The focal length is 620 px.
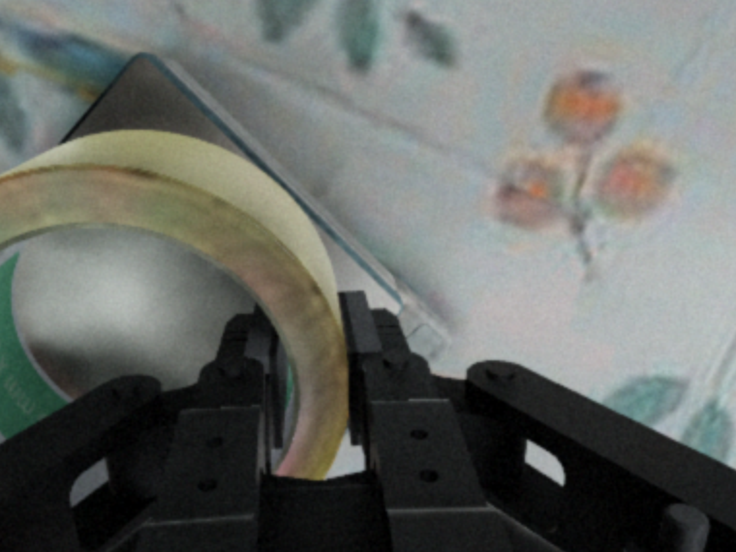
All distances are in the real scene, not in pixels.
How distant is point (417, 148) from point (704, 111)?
0.08 m

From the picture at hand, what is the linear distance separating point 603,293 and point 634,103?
5.8 cm

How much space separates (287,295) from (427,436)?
47 millimetres

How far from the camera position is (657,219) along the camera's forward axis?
0.20 meters

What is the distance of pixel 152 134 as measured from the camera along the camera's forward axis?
0.14 m

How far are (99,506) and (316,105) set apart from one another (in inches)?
4.62

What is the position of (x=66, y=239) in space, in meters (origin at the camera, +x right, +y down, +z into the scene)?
(-0.081, -0.010, 0.160)

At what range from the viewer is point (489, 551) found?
0.208 ft

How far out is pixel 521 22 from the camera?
17.4 centimetres

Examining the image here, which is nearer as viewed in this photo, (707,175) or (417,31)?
(417,31)

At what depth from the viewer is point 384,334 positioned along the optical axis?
0.462ft

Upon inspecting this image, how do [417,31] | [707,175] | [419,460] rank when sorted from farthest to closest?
[707,175]
[417,31]
[419,460]

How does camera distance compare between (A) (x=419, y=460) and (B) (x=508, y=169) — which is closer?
(A) (x=419, y=460)

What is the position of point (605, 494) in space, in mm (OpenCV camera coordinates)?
(34, 32, 92)

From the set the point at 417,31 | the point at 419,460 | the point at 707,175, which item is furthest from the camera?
the point at 707,175

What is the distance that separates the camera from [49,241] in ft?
0.53

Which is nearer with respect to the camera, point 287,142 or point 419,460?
point 419,460

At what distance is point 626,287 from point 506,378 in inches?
4.39

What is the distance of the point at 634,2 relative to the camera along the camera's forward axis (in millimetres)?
176

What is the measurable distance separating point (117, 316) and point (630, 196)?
0.15 m

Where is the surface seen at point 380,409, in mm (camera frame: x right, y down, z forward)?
(2, 20, 93)

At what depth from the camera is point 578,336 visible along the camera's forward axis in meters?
0.21

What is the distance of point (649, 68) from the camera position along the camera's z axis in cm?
18.2
